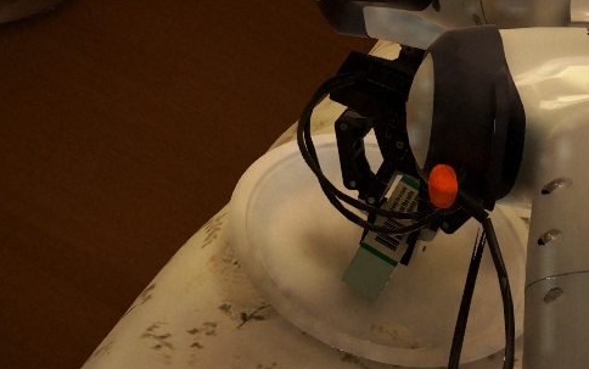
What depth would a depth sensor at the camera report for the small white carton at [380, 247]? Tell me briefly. 239 cm.
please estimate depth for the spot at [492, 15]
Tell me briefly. Around 193 cm.
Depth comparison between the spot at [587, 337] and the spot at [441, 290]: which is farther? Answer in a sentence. The spot at [441, 290] is the more distant one.
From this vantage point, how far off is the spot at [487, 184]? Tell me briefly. Roughly 177 cm.
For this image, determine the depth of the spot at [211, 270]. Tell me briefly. Estimated at 246 cm.
